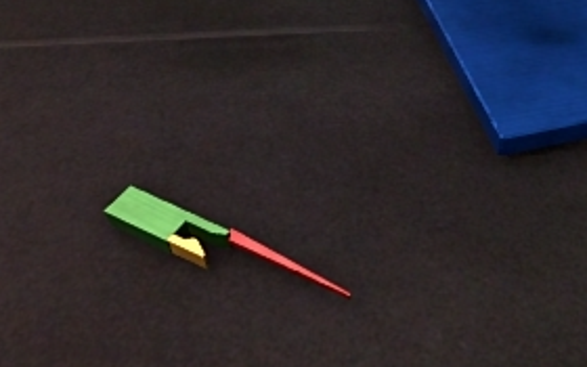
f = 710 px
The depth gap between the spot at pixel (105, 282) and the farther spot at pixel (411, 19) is 8.6 cm.
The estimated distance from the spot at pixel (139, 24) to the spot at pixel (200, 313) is 16.7 cm.
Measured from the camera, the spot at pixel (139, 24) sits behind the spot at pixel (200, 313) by 11.3 cm.
